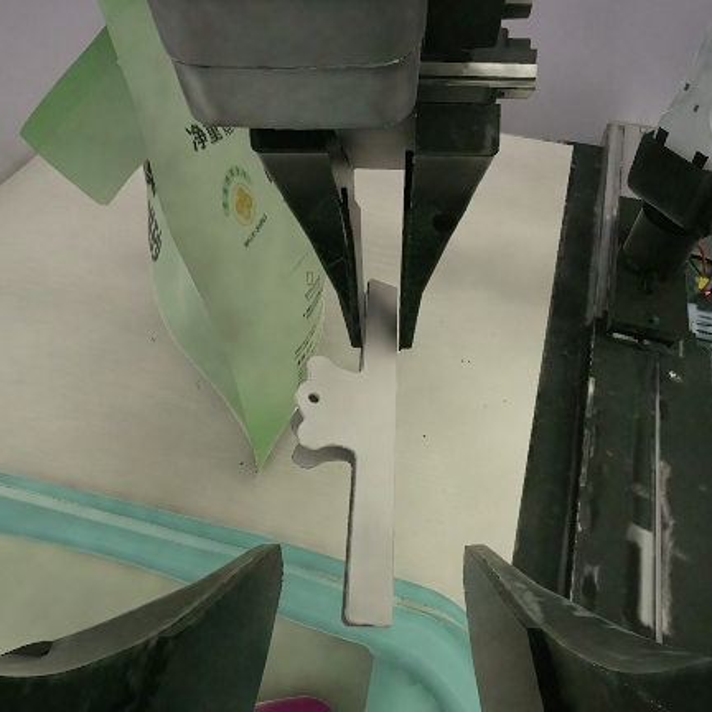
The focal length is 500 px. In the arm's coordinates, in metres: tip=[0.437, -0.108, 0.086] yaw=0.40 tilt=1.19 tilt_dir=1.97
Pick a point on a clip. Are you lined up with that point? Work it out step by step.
Clip: pixel (325, 407)
Going straight down, the gripper lands at: (374, 579)
Error right in the picture ~ -0.021 m
Error up in the picture ~ 0.061 m
Picture right, in the arm's axes = (cos(yaw), sin(yaw)) = (cos(0.40), sin(0.40)) = (0.921, 0.389)
Picture up, in the arm's axes = (-sin(yaw), cos(yaw)) = (-0.389, 0.921)
Move = error right * picture right + error up * picture up = -0.021 * (0.921, 0.389) + 0.061 * (-0.389, 0.921) = (-0.043, 0.048) m
Target = tip + move = (0.437, -0.108) + (-0.043, 0.048) = (0.394, -0.060) m
Distance to move = sqrt((-0.043)**2 + 0.048**2) = 0.064 m
Lined up (within 0.02 m)? 0.064 >= 0.02, so no
